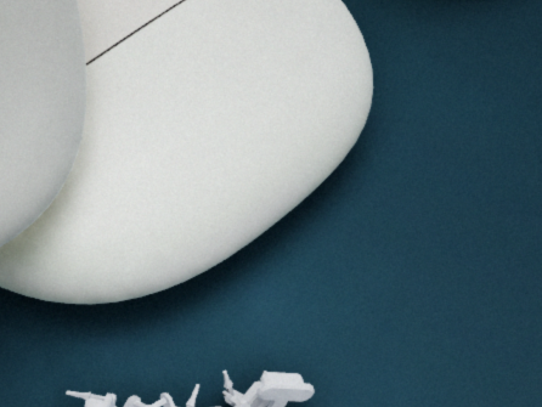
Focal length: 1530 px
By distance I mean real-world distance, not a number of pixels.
**Tell me how far it is between point 489,290 and point 333,34. Tell me briefly.**
Just about 0.061 metres.

**Tell me how far it is between point 191,374 and point 270,60. Tell me briefly.**
Just about 0.065 metres.

**Tell me how far it is between point 156,205 and point 470,90. Tell me briefly.**
Just about 0.095 metres.

